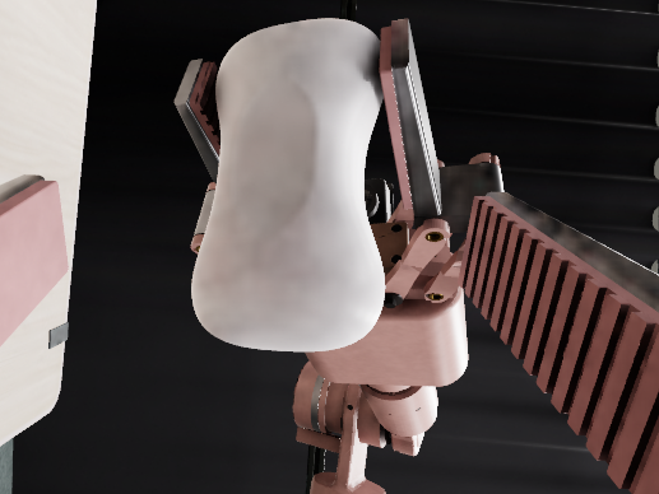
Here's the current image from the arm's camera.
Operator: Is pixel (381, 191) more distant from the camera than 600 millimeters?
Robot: No
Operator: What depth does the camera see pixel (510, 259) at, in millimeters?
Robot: 84 millimeters
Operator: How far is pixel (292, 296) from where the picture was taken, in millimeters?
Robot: 109 millimeters
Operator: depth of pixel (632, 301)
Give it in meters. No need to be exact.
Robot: 0.06 meters
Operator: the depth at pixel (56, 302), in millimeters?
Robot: 496 millimeters
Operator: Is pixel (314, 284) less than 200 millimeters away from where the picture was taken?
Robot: Yes
